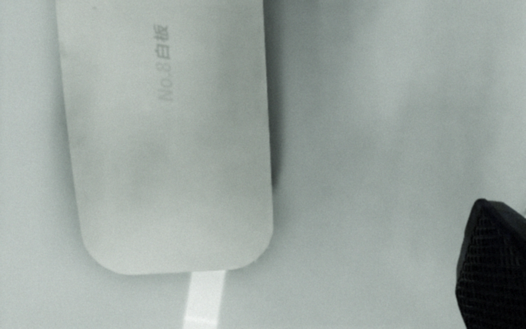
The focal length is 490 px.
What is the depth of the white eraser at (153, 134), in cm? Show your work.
True size ~ 5.9 cm
Endpoints: (68, 138), (268, 129)
Size in pixels = sqrt((268 - 68)**2 + (138 - 129)**2) = 200 px
Distance = focal length * true size / size in pixels = 490 * 5.9 / 200 = 14.5 cm
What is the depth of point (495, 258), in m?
0.088
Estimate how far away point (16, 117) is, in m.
0.172
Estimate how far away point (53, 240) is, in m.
0.177
